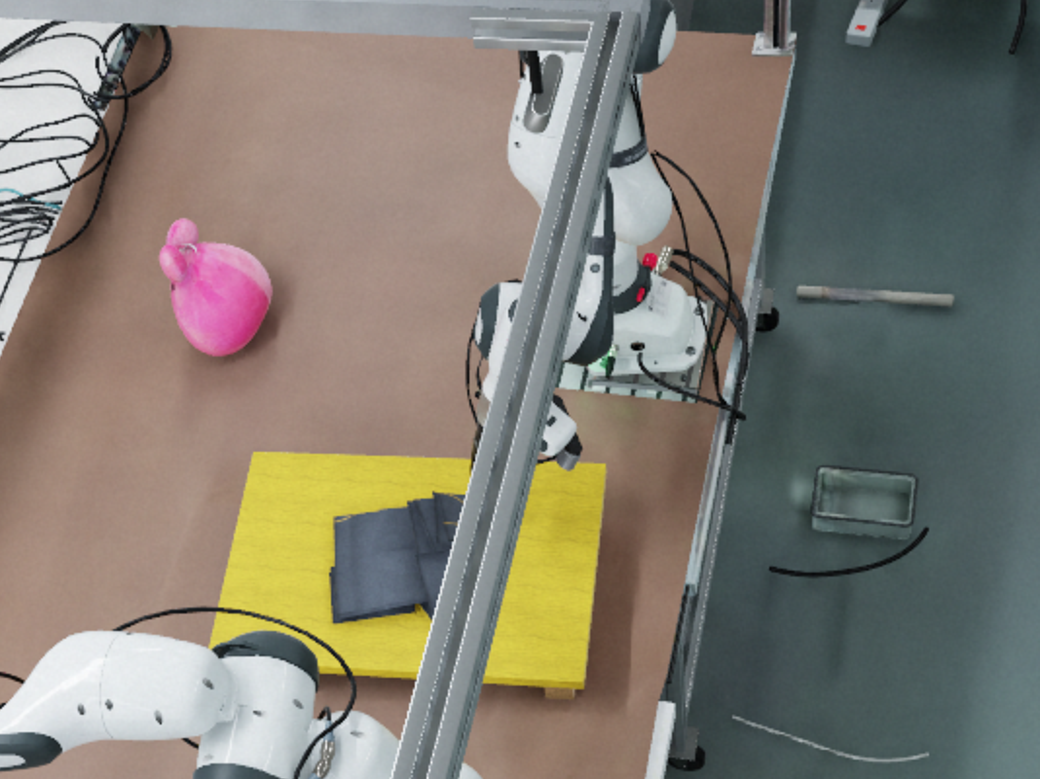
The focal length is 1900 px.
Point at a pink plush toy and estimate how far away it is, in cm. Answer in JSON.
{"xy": [224, 312], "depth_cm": 303.0}
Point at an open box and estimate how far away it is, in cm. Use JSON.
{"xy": [854, 501], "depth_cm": 361.4}
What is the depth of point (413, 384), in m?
3.012
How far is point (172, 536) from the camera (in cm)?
292.6
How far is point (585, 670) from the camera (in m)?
2.581
